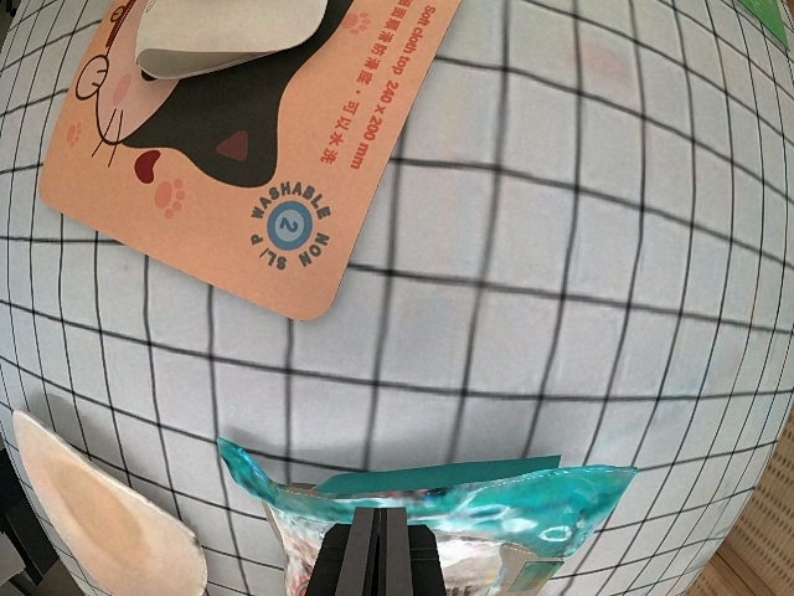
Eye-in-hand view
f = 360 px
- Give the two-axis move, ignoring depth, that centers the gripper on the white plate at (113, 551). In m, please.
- Jog 0.23 meters left and 0.14 meters down.
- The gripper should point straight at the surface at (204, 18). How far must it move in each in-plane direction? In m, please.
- Shift 0.07 meters left and 0.18 meters up.
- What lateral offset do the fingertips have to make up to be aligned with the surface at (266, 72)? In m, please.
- It's 0.05 meters left.
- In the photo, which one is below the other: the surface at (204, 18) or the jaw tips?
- The jaw tips appear below the surface at (204, 18) in the photo.
